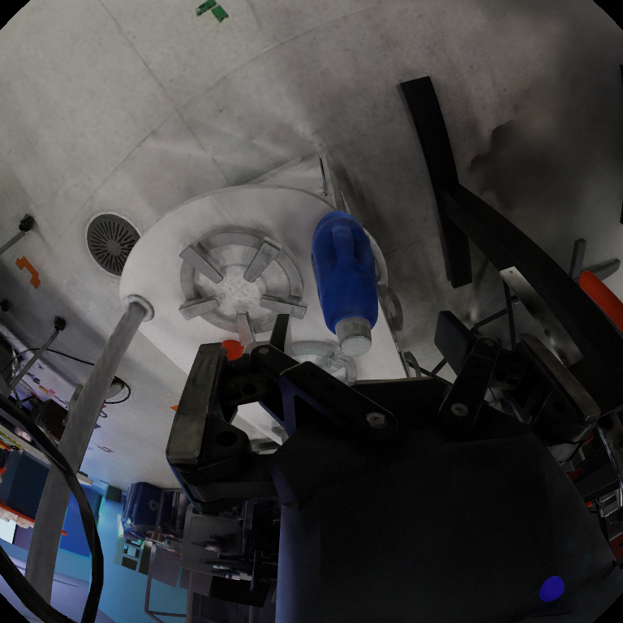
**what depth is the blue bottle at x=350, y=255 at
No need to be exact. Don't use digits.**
Nineteen centimetres

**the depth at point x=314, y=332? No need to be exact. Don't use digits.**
Thirty-five centimetres

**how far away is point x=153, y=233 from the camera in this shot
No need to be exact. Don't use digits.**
Twenty-five centimetres

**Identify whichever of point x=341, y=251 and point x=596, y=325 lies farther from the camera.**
Point x=596, y=325

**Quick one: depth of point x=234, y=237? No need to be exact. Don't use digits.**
Twenty-five centimetres

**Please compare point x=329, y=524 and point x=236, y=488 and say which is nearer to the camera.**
Point x=329, y=524

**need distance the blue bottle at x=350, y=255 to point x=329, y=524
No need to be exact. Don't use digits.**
Seventeen centimetres

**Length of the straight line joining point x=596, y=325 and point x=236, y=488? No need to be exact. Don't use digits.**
Thirty-nine centimetres

